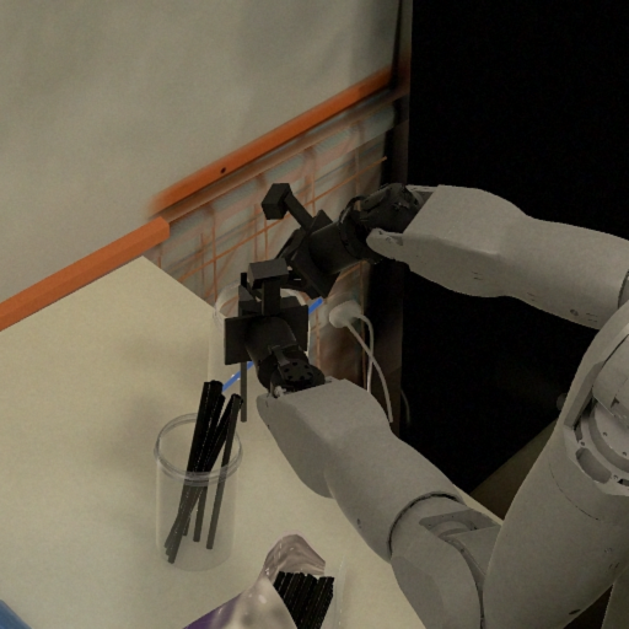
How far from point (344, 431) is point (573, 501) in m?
0.51

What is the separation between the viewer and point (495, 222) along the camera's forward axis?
2.20m

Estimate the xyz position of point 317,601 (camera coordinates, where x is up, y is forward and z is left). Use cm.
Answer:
(-33.4, 225.3, -0.4)

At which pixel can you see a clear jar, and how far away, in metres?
(199, 542), 2.277 metres

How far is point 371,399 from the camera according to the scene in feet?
6.85

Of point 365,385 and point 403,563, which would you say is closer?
point 403,563

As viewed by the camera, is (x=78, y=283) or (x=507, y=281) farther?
(x=78, y=283)

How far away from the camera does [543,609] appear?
1.68 metres

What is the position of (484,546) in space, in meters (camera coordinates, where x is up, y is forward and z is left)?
(-0.216, 1.801, -0.158)

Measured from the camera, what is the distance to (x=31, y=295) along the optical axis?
262.8 centimetres

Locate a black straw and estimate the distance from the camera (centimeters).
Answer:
(198, 423), 225.8 centimeters

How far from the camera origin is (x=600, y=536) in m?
1.58

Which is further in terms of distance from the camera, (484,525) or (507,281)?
(507,281)

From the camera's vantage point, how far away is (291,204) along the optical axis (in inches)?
92.12

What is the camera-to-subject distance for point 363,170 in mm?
3063

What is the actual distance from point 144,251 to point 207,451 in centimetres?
55.5

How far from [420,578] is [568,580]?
226mm

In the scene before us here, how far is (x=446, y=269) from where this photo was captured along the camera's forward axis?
88.03 inches

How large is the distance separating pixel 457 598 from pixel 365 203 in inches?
25.60
